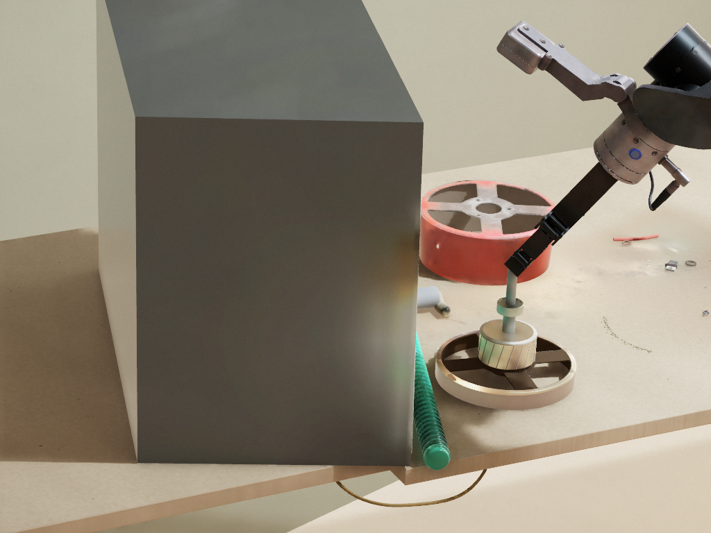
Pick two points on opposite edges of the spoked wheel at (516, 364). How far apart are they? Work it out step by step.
True span ≈ 10.6 cm
Edges: (477, 330), (559, 401)
Span in pixels = sqrt((559 - 477)^2 + (401 - 330)^2) = 108 px
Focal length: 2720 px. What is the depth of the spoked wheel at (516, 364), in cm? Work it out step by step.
Depth = focal length * true span / span in pixels = 2720 * 10.6 / 108 = 267.0 cm
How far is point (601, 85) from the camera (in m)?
2.508
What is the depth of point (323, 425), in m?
2.494
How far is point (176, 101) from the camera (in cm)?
239.8
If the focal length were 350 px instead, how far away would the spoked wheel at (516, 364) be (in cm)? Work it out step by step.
Depth = focal length * true span / span in pixels = 350 * 10.6 / 108 = 34.4 cm
